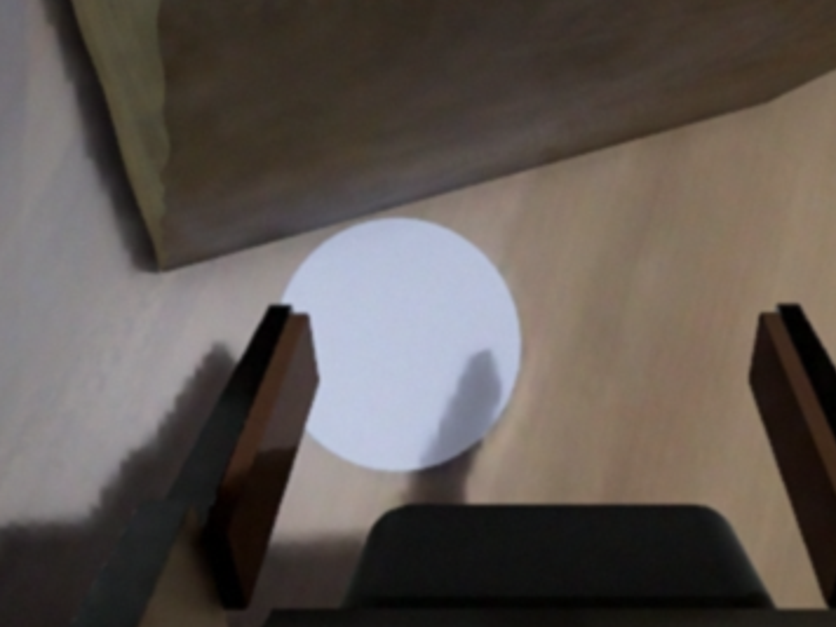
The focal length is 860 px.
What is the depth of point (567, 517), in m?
0.05
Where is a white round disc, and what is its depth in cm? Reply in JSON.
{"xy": [423, 339], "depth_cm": 26.3}
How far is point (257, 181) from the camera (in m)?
0.16
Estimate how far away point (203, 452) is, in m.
0.11
